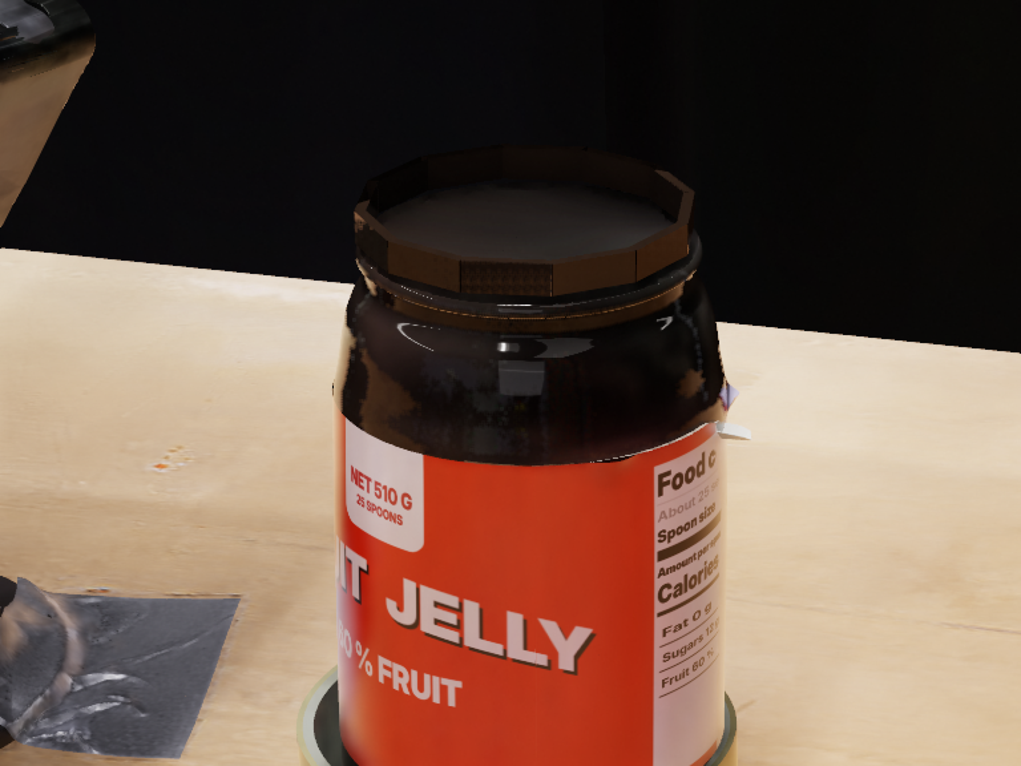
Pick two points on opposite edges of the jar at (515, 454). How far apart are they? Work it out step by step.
True size: about 7.0 cm
Endpoints: (334, 454), (727, 454)
Size in pixels = 727 - 334 = 393 px
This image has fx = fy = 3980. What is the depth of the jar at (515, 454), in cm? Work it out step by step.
Depth = focal length * true size / size in pixels = 3980 * 7.0 / 393 = 70.9 cm
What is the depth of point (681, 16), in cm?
129.6
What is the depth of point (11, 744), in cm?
79.1
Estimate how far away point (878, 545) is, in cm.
87.2
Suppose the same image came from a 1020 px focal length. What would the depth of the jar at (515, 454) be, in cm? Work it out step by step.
Depth = focal length * true size / size in pixels = 1020 * 7.0 / 393 = 18.2 cm
